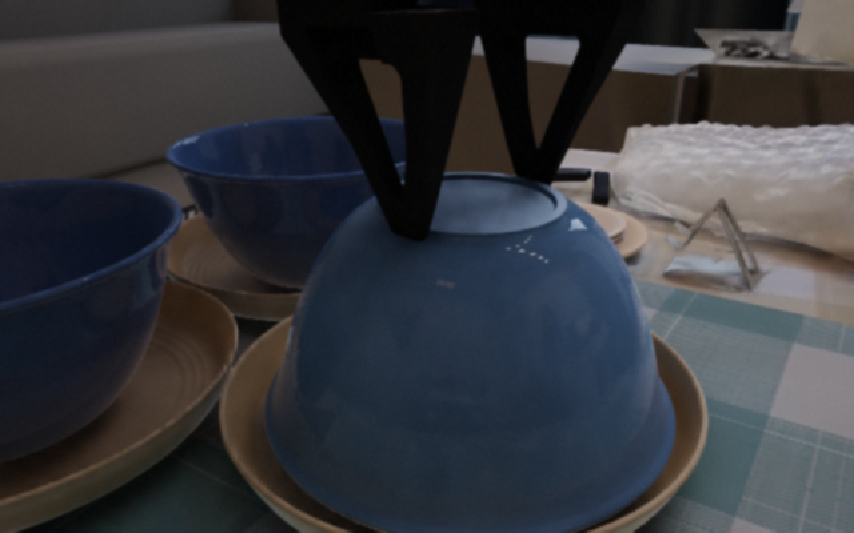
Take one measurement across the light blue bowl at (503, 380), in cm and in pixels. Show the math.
True span ~ 13.5 cm
Opposite edges: (284, 352), (655, 352)
Span in the image = 655 - 284 = 371 px
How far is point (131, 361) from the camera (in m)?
0.280
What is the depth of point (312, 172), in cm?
49.8
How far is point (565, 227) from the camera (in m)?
0.236
